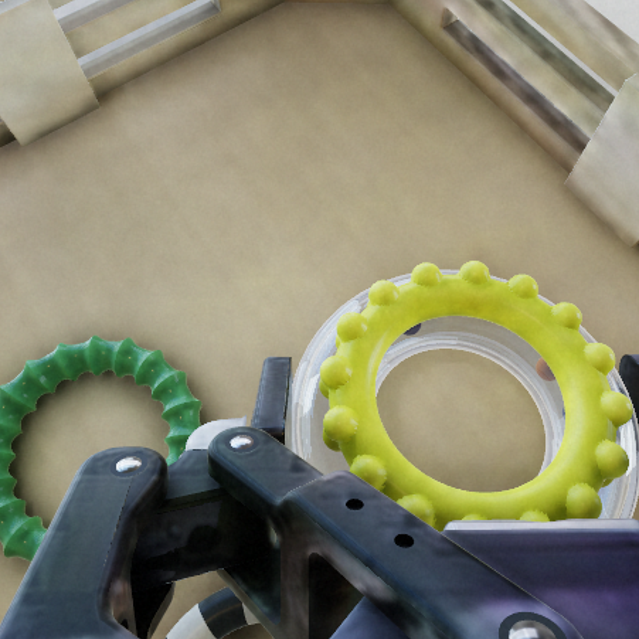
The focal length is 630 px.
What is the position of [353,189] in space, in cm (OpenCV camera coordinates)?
(1.2, -4.4, 21.1)

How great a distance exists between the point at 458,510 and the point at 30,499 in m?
0.119

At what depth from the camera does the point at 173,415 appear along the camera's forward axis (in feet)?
0.575

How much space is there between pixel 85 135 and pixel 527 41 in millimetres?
154

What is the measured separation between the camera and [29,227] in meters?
0.208

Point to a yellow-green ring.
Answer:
(359, 346)

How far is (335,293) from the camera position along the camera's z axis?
0.197 m

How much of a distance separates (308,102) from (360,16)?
4.8 cm

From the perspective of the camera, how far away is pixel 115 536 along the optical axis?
9.1 centimetres

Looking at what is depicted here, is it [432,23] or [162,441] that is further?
[432,23]

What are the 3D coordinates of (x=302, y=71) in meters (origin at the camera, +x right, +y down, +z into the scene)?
(-0.006, -0.093, 0.230)

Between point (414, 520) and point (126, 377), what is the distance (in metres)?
0.124

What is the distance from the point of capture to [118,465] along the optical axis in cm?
10.6

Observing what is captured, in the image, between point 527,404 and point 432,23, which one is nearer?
point 527,404

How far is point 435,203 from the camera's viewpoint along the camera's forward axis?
0.683ft

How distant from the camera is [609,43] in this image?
16.9cm

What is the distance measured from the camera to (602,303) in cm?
19.4
